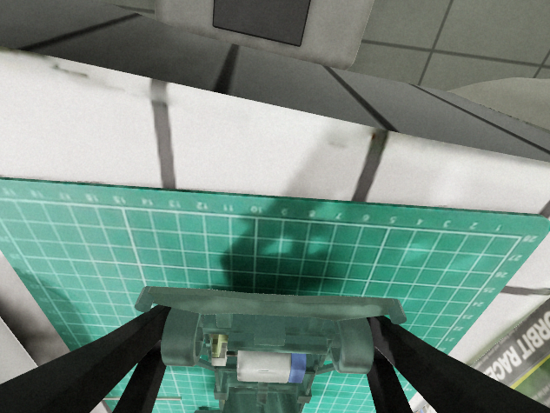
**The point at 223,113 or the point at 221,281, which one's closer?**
the point at 223,113

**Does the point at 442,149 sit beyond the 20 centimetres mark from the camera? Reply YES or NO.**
NO

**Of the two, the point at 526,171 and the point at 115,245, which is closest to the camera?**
the point at 526,171

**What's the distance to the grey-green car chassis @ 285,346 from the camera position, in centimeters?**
9.1 centimetres

